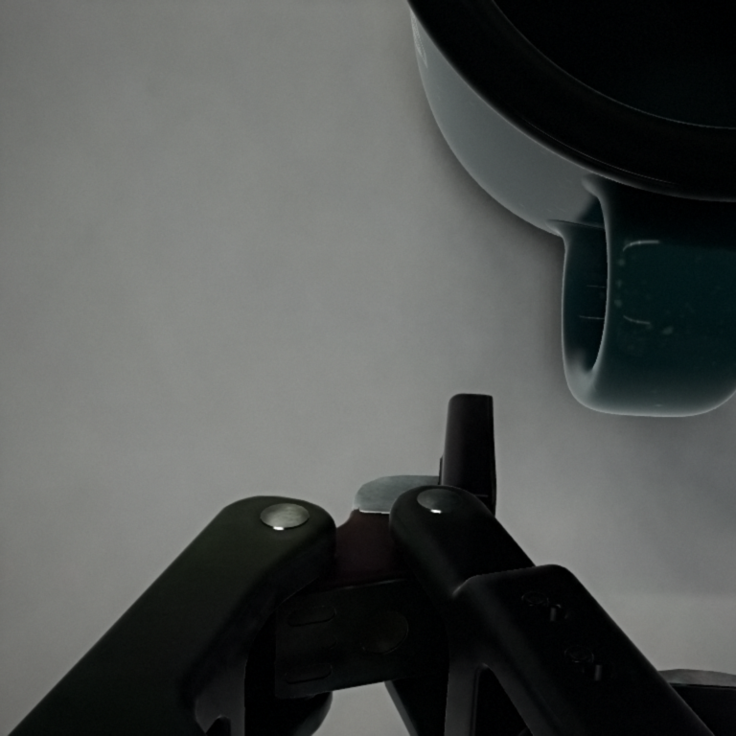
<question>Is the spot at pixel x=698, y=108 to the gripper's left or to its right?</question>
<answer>right</answer>
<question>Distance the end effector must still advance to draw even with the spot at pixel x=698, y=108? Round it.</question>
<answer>approx. 7 centimeters</answer>
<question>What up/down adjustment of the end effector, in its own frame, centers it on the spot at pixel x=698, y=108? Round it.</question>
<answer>5 centimeters up</answer>
